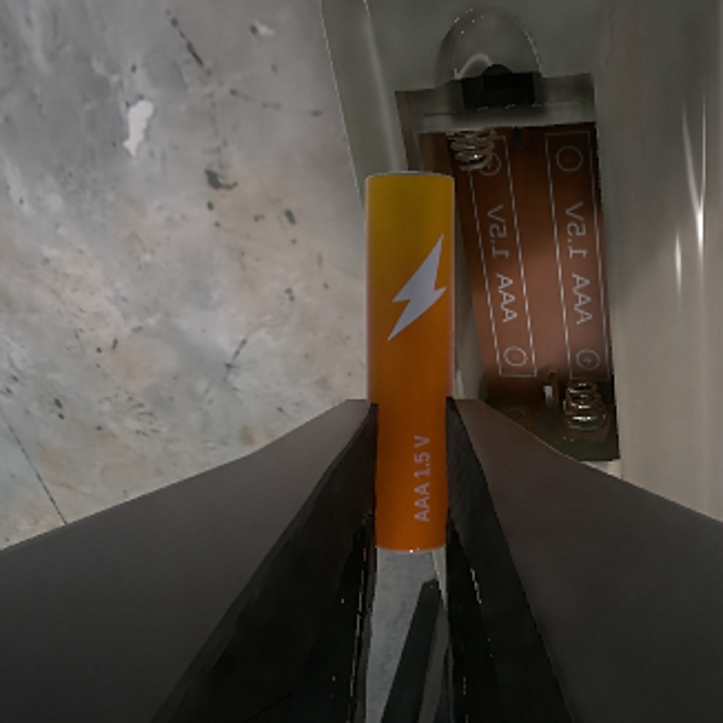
> I want to know how far the spot at pixel <670, 267> is from the camera. Answer in cm. Just the number.
9.1
> The spot at pixel <704, 94> is how far from the camera? Answer in cm. Just the number.
8.1
> Give me the range from the camera to the spot at pixel <449, 9>. Answer in cm. Just the number.
8.1
> Distance of the spot at pixel <103, 373> from the lens? Answer in cm. Just the number.
17.4
